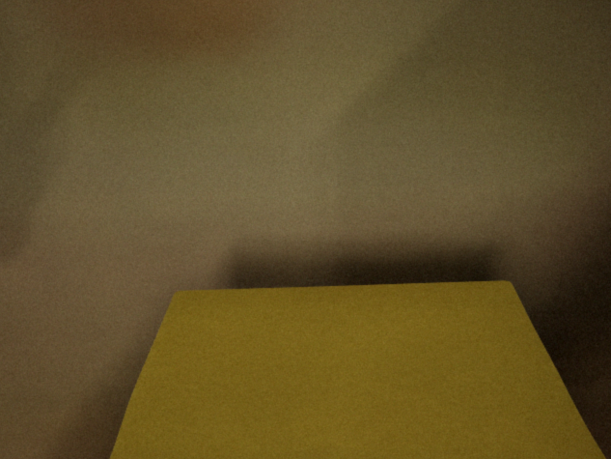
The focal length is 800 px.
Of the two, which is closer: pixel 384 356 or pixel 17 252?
pixel 384 356

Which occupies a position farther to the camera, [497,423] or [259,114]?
[259,114]

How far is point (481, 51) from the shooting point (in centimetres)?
15.5

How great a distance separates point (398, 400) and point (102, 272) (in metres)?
0.090

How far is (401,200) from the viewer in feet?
0.548

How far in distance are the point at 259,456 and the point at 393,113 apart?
8.5 cm

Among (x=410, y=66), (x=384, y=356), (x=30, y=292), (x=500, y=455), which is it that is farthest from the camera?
(x=30, y=292)

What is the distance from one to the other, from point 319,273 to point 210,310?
0.045 metres

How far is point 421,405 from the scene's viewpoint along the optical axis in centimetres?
10.5

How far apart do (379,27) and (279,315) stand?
0.200 ft

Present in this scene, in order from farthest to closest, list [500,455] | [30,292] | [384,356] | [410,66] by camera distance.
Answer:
[30,292] → [410,66] → [384,356] → [500,455]

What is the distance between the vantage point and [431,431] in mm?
99

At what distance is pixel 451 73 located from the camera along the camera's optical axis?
0.515 feet

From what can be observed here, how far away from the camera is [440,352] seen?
4.62 inches

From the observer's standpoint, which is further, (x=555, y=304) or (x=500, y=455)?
(x=555, y=304)

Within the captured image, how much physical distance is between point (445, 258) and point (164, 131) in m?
0.065

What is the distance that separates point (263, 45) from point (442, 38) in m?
0.035

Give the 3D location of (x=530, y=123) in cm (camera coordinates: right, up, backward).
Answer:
(4.5, 2.1, -16.0)

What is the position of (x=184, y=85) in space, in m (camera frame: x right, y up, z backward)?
(-0.024, 0.029, -0.160)

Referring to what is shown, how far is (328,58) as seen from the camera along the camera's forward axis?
0.515 feet

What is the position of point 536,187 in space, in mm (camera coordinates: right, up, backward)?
(48, 9, -165)

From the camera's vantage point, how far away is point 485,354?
116 mm

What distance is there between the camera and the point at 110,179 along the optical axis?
6.60 inches
